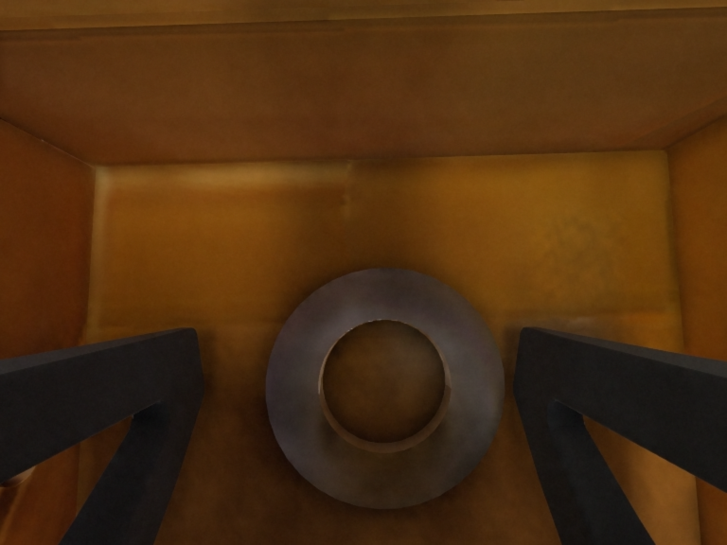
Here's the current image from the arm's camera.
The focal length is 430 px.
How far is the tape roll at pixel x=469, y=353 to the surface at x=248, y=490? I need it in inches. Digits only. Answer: 2.1
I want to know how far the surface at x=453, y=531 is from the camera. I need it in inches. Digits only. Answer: 3.4
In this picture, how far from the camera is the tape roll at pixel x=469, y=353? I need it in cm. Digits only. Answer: 8.3
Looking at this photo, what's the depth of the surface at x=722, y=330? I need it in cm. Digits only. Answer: 7.9
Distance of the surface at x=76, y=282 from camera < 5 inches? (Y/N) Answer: Y.
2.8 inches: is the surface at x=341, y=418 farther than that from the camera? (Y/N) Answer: Y.
